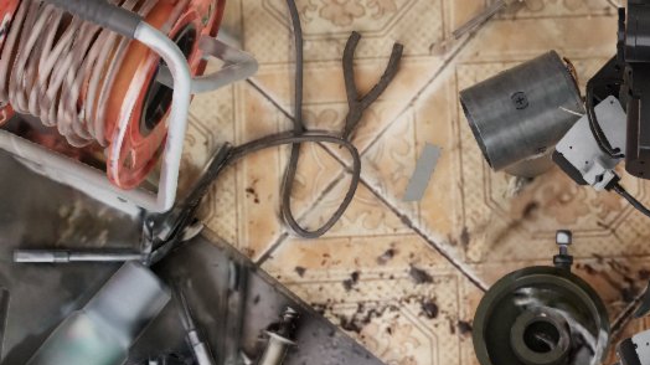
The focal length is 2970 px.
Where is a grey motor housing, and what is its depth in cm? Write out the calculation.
Pixel: (507, 112)
Endpoints: (509, 68), (545, 149)
Apparent size = √((545 − 509)² + (149 − 68)²) = 89 px
Actual size ≈ 8.4 cm
Depth = focal length × actual size / apparent size = 2970 × 8.4 / 89 = 280.3 cm
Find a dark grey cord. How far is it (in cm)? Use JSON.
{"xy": [289, 179], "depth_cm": 294.3}
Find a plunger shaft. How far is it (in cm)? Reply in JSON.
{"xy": [277, 356], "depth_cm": 289.1}
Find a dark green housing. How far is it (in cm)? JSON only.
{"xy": [543, 310], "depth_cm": 284.1}
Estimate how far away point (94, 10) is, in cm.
267.2
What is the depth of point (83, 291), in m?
2.94
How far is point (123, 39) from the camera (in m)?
2.74
